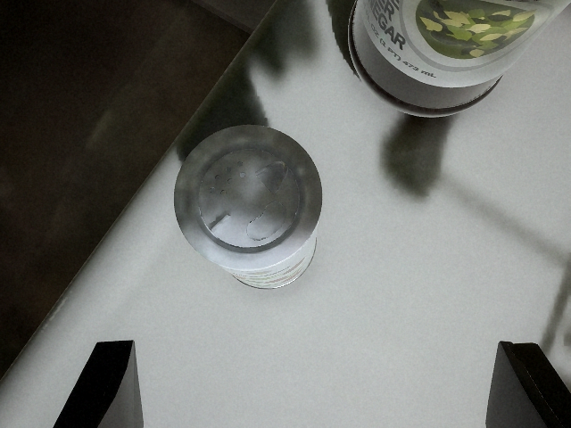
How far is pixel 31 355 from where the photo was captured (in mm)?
250

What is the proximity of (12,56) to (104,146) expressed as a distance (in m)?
0.26

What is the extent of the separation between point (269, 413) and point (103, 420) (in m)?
0.16

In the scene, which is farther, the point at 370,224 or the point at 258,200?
the point at 370,224

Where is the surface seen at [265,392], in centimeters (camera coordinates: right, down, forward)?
(-0.8, 7.2, 25.0)

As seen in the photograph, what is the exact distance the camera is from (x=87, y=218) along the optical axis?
117.3cm

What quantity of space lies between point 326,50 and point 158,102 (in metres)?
0.99

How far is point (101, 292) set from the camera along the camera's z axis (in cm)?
25.4

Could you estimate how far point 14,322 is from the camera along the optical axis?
1.14 meters

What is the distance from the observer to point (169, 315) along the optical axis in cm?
25.4

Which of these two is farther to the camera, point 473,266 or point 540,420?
point 473,266

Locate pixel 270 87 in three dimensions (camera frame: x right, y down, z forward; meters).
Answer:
(-0.006, -0.054, 0.269)

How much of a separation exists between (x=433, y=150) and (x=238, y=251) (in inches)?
5.13

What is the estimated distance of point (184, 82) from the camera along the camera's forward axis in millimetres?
1218

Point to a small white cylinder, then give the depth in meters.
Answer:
(265, 217), 0.172 meters

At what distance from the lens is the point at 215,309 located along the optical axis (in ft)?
0.84

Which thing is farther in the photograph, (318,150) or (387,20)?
(318,150)

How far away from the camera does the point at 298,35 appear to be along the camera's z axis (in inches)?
10.73
